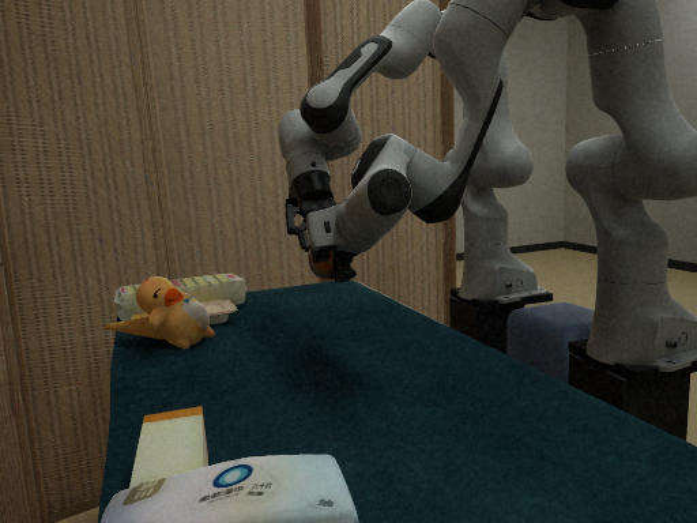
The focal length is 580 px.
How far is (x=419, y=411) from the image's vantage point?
34.40 inches

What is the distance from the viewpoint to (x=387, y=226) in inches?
35.13

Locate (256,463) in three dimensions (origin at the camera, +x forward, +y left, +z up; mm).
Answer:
(537, 85, -187)

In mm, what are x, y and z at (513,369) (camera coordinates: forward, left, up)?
(1023, -292, -191)

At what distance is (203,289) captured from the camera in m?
1.529

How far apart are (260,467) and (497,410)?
1.488 ft

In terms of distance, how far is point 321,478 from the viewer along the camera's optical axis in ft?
1.706

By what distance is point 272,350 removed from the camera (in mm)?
1187

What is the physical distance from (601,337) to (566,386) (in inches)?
5.20

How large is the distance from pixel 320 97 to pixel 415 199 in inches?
13.64

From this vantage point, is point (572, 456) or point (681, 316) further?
point (681, 316)

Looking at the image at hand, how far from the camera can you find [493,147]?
1366mm

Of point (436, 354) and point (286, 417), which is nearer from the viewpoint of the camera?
point (286, 417)

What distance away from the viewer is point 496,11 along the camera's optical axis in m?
0.861

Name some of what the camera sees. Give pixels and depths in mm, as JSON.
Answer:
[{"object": "yellow plush toy", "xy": [164, 298], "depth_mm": 1219}, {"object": "food box", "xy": [229, 305], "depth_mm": 1443}]

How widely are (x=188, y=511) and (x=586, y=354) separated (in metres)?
0.814

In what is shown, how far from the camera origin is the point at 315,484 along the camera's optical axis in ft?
1.677

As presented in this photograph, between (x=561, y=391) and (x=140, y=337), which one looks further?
(x=140, y=337)
